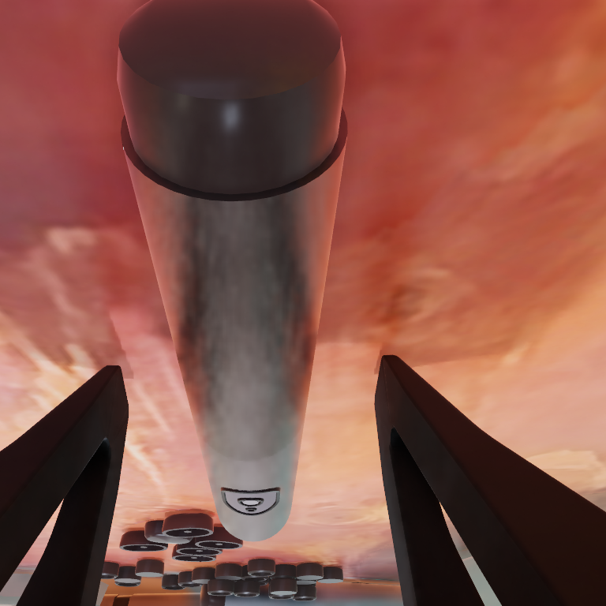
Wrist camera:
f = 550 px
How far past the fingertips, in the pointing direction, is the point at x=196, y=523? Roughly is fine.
Still 3 centimetres.

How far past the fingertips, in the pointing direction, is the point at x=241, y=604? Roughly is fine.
Still 7 centimetres.

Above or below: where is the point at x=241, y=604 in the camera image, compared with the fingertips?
The point at x=241, y=604 appears below the fingertips in the camera image.

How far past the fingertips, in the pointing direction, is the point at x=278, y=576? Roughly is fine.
Still 7 centimetres.

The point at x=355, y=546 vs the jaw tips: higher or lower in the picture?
In the picture, the point at x=355, y=546 appears lower than the jaw tips.

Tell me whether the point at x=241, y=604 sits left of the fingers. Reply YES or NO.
YES.

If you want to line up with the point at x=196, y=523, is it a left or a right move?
Left, I think.

